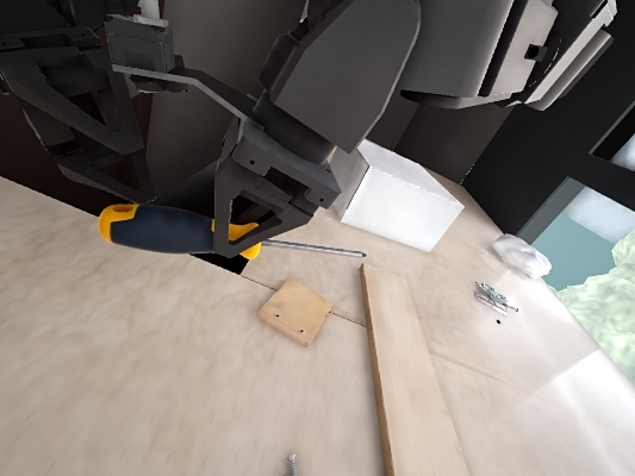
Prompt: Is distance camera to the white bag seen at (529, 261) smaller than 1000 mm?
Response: yes

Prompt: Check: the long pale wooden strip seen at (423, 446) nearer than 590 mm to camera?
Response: yes

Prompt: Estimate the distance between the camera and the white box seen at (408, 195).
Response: 589 mm

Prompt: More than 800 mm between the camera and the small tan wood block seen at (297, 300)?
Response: no

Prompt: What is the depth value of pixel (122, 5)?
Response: 486 mm

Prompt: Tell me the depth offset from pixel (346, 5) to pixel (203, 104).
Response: 1608 mm

